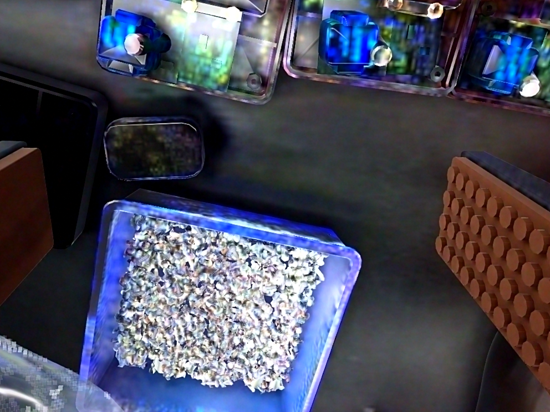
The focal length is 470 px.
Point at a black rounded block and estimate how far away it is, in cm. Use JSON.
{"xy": [162, 157], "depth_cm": 20.9}
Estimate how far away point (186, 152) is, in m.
0.209
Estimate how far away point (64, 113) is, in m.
0.201
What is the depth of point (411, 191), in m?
0.230
